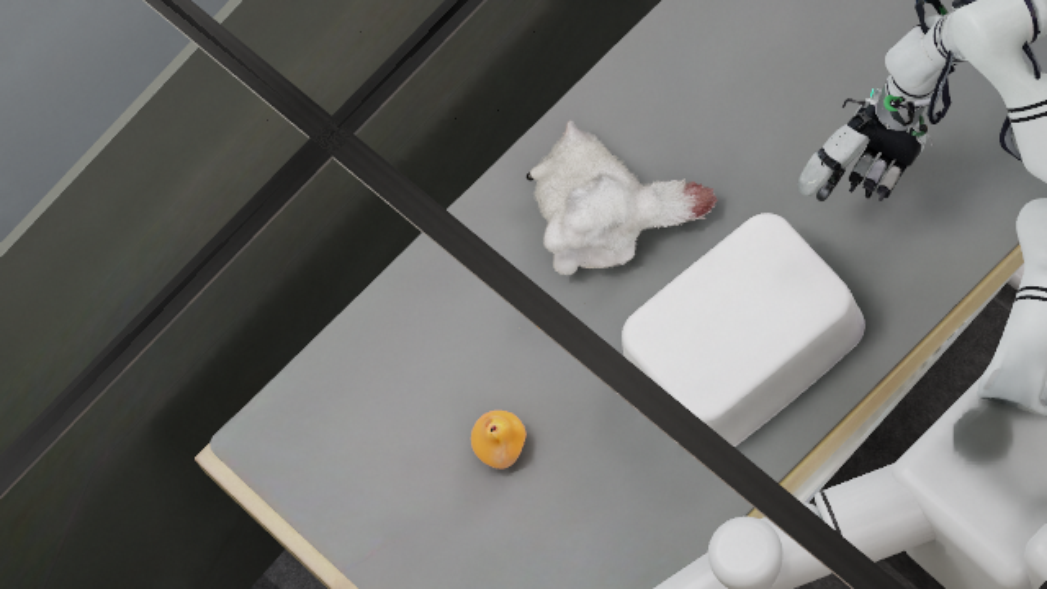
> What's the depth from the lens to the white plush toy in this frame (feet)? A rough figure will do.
14 feet
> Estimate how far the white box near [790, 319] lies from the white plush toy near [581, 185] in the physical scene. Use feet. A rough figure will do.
1 foot
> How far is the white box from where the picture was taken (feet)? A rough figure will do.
14 feet
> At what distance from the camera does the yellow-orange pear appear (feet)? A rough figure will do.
14 feet
